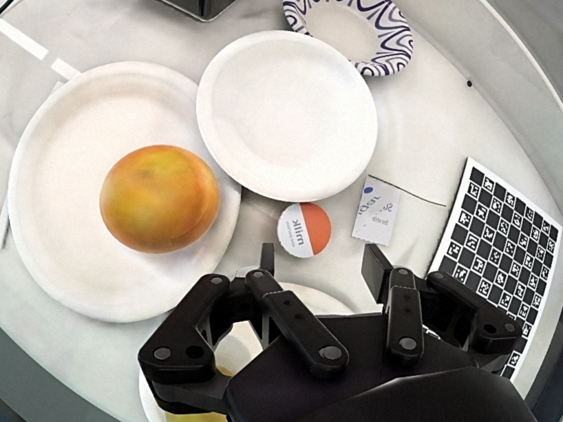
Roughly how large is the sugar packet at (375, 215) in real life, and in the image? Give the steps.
Real size ≈ 5.9 cm
Opposite edges: (369, 241), (384, 183)
Apparent size = √((384 − 369)² + (241 − 183)²) = 60 px
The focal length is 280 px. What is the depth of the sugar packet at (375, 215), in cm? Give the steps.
Depth = focal length × real size ÷ apparent size = 280 × 5.9 ÷ 60 = 27.5 cm
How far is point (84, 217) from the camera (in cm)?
19.7
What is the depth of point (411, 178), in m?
0.276
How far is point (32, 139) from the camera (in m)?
0.174
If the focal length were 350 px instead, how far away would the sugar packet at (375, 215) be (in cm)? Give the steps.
Depth = focal length × real size ÷ apparent size = 350 × 5.9 ÷ 60 = 34.4 cm
